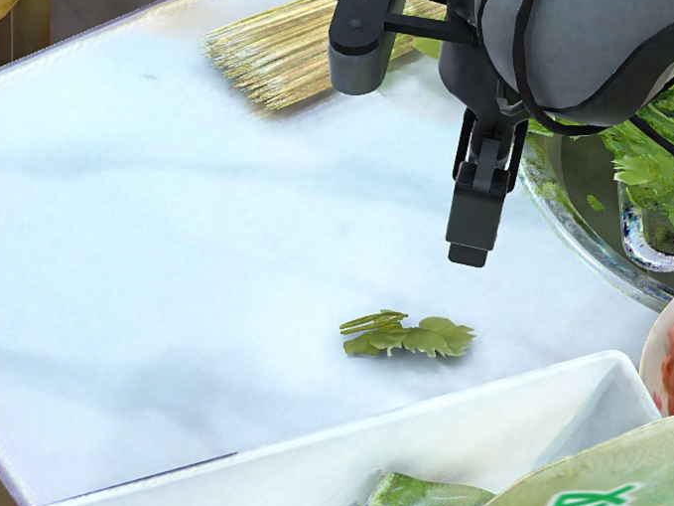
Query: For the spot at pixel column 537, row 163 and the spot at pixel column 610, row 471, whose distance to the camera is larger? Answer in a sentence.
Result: The spot at pixel column 537, row 163 is the farther one.
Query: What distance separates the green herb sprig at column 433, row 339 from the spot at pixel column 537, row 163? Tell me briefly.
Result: Close to 0.19 m.
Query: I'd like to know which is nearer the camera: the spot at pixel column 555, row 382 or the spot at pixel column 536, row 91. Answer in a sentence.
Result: Pretty sure it's the spot at pixel column 536, row 91.
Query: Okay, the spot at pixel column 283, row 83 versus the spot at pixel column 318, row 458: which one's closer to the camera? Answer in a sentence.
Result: The spot at pixel column 318, row 458 is nearer.
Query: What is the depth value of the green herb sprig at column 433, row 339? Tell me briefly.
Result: Close to 1.31 m.
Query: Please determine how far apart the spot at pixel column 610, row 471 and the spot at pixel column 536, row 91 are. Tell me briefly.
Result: Just about 0.34 m.
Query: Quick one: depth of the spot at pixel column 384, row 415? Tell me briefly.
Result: Approximately 1.21 m.
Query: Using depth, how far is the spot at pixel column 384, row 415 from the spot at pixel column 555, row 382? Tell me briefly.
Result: ~0.11 m
